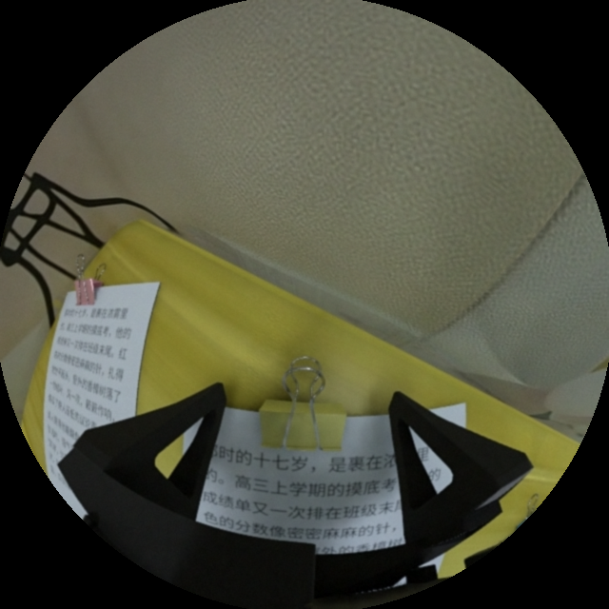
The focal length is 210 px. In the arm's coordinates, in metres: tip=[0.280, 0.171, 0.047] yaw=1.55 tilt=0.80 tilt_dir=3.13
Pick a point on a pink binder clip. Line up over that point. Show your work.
Pink binder clip: at (88, 285)
Going straight down, the gripper lands at: (307, 400)
Error right in the picture ≈ -0.256 m
Error up in the picture ≈ 0.072 m
Picture right, in the arm's axes = (cos(yaw), sin(yaw)) = (cos(1.55), sin(1.55)) = (0.021, 1.000)
Picture up, in the arm's axes = (-sin(yaw), cos(yaw)) = (-1.000, 0.021)
Move = error right × picture right + error up × picture up = -0.256 × (0.021, 1.000) + 0.072 × (-1.000, 0.021) = (-0.077, -0.254) m
Goal = tip + move = (0.280, 0.171) + (-0.077, -0.254) = (0.203, -0.083) m
Distance to move = √((-0.077)² + (-0.254)²) = 0.265 m
Lined up to begin with (within 0.02 m)? 0.265 ≥ 0.02, so no
